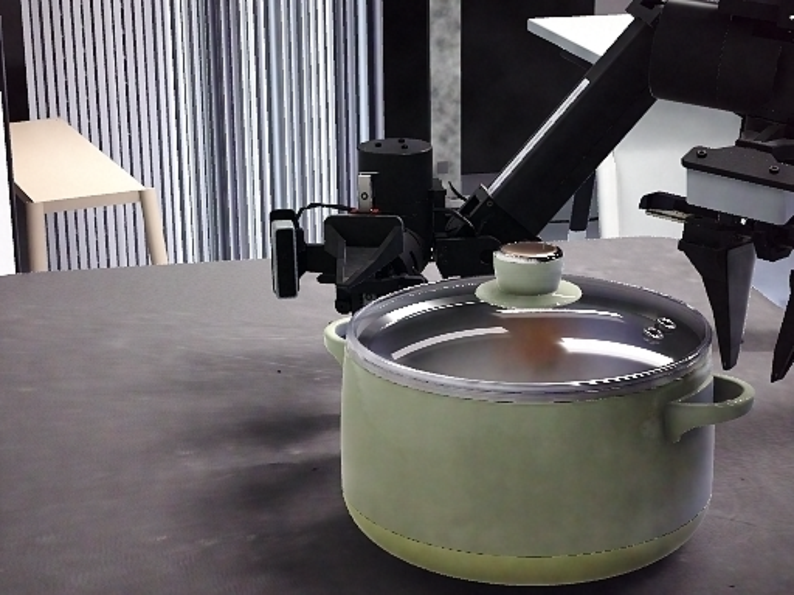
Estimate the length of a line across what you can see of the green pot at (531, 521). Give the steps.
True size ≈ 23.8 cm
Opposite edges: (341, 443), (713, 474)
Apparent size = sqrt((713 - 341)^2 + (474 - 443)^2) = 373 px
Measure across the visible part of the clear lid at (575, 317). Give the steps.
True size ≈ 23.2 cm
Opposite edges: (352, 317), (703, 317)
Apparent size = 703 - 352 = 351 px
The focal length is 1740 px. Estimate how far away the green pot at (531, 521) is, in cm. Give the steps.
Depth = focal length * true size / apparent size = 1740 * 23.8 / 373 = 111.0 cm
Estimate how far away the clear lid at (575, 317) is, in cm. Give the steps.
Depth = focal length * true size / apparent size = 1740 * 23.2 / 351 = 115.0 cm
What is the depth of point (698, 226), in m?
1.042
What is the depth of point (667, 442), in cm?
106.8
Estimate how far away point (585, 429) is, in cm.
103.9
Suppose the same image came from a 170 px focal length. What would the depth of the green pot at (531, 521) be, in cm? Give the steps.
Depth = focal length * true size / apparent size = 170 * 23.8 / 373 = 10.8 cm
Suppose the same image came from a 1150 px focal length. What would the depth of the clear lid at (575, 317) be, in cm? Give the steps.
Depth = focal length * true size / apparent size = 1150 * 23.2 / 351 = 76.0 cm
